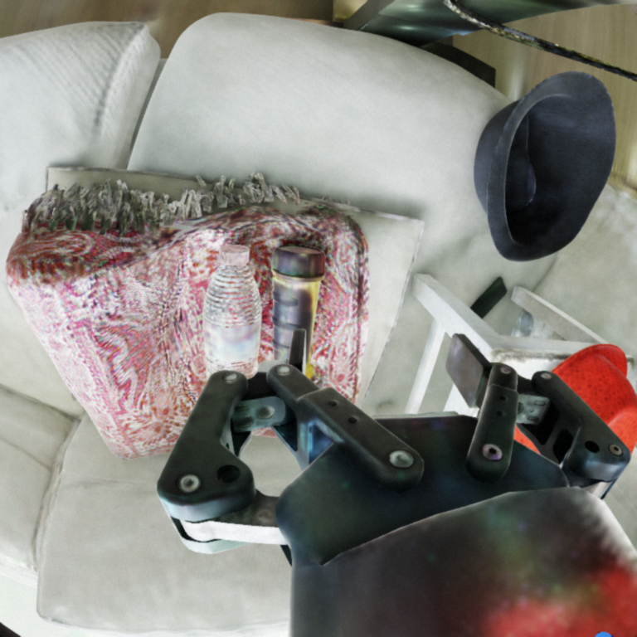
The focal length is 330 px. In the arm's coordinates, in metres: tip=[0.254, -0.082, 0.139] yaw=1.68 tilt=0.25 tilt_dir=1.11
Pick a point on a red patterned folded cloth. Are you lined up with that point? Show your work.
Red patterned folded cloth: at (149, 275)
Where the gripper would land: (310, 238)
Offset right in the image ~ -0.161 m
Offset up in the image ~ -0.011 m
Image right, in the arm's axes = (cos(yaw), sin(yaw)) = (cos(1.68), sin(1.68)) = (-0.109, 0.994)
Image up, in the arm's axes = (-sin(yaw), cos(yaw)) = (-0.994, -0.109)
Move = offset right * image right + offset up * image up = -0.161 * (-0.109, 0.994) + (-0.011) * (-0.994, -0.109) = (0.028, -0.159) m
Target = tip + move = (0.254, -0.082) + (0.028, -0.159) = (0.282, -0.241) m
Distance to move = sqrt(0.028**2 + (-0.159)**2) = 0.161 m
Lined up (within 0.02 m)? 0.161 >= 0.02, so no
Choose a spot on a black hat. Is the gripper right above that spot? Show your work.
Black hat: at (543, 153)
Where the gripper would land: (310, 238)
Offset right in the image ~ 0.350 m
Offset up in the image ~ 0.137 m
Image right, in the arm's axes = (cos(yaw), sin(yaw)) = (cos(1.68), sin(1.68)) = (-0.109, 0.994)
Image up, in the arm's axes = (-sin(yaw), cos(yaw)) = (-0.994, -0.109)
Move = offset right * image right + offset up * image up = 0.350 * (-0.109, 0.994) + 0.137 * (-0.994, -0.109) = (-0.174, 0.333) m
Target = tip + move = (0.254, -0.082) + (-0.174, 0.333) = (0.080, 0.251) m
Distance to move = sqrt((-0.174)**2 + 0.333**2) = 0.376 m
Lined up (within 0.02 m)? 0.376 >= 0.02, so no
